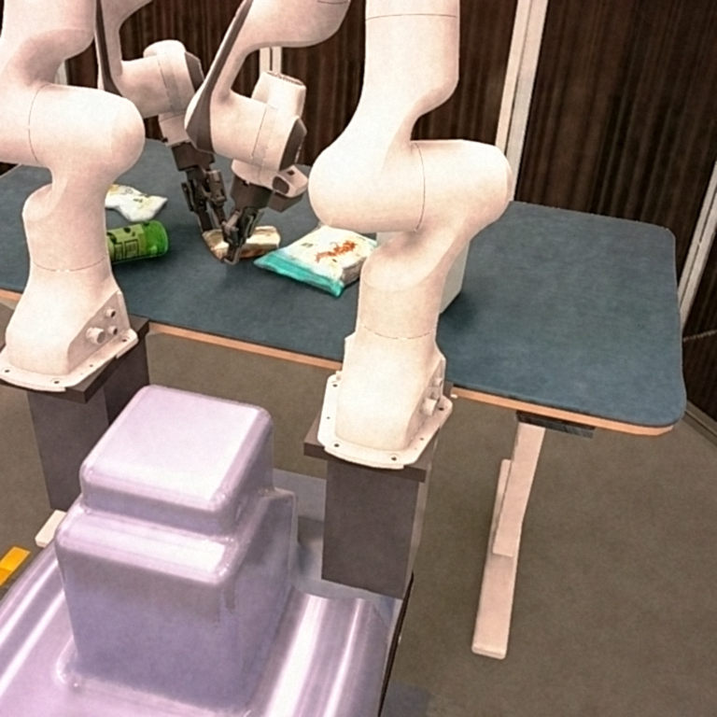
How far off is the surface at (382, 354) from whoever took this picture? Approx. 3.7 feet
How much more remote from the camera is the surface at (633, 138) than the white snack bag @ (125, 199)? Approx. 1.3 feet
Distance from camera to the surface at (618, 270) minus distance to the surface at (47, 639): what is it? Approx. 1.1 feet
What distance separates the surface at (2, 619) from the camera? Approx. 4.3 feet
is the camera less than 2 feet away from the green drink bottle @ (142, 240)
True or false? False
